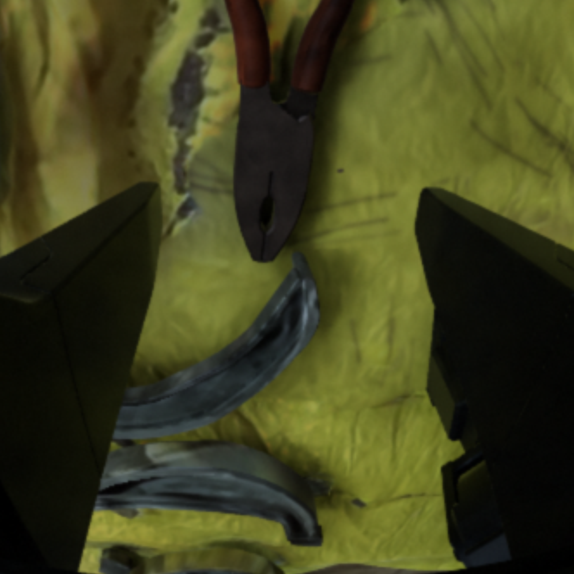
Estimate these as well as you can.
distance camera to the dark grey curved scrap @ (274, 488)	28.6 centimetres
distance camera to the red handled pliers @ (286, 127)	20.0 centimetres
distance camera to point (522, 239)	8.0 centimetres
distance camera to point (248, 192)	21.2 centimetres
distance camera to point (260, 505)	29.7 centimetres
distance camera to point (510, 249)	7.6 centimetres
